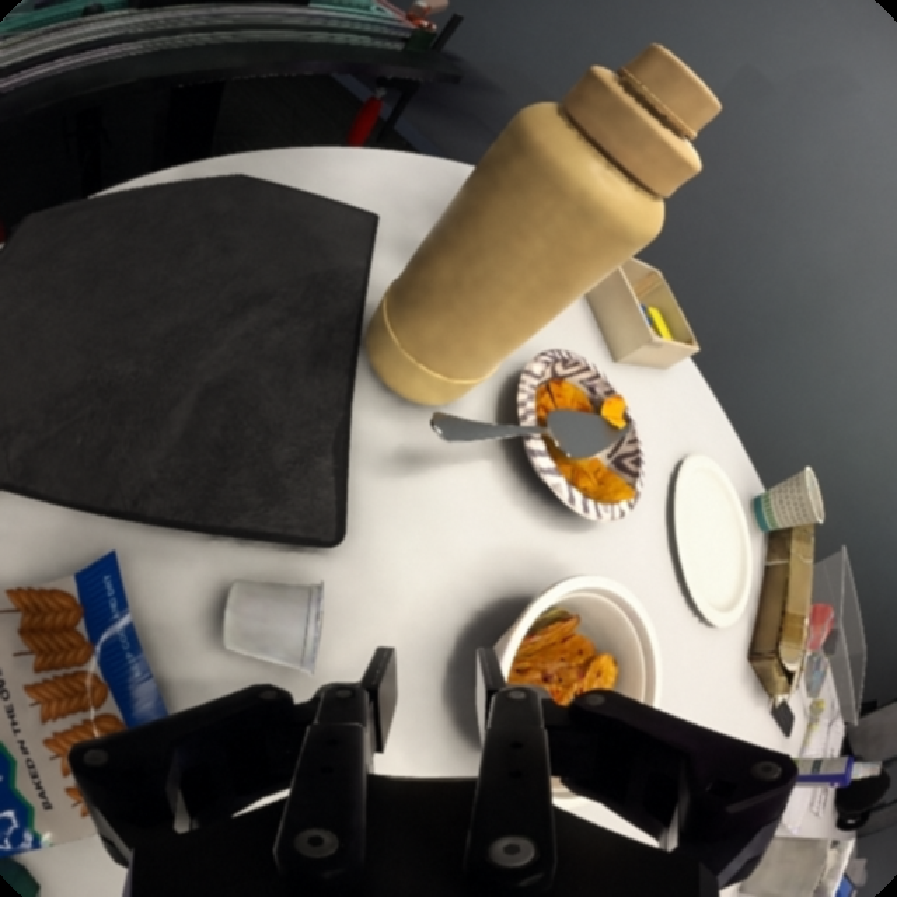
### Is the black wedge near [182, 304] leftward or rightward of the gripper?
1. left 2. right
1

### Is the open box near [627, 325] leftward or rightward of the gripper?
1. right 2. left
1

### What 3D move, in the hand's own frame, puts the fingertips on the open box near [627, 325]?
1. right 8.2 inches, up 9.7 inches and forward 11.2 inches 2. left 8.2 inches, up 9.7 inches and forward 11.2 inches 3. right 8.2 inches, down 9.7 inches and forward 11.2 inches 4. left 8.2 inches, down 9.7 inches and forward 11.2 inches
1

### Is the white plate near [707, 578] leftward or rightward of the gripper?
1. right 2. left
1

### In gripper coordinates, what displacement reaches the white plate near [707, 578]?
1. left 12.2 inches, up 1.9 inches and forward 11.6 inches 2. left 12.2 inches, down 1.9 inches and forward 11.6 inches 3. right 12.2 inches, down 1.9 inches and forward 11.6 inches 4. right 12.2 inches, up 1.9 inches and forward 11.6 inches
3

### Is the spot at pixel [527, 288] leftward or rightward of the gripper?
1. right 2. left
1

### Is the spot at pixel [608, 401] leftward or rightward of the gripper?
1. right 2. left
1

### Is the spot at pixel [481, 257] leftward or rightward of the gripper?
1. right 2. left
1

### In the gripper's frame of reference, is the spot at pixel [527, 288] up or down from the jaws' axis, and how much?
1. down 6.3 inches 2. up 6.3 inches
2

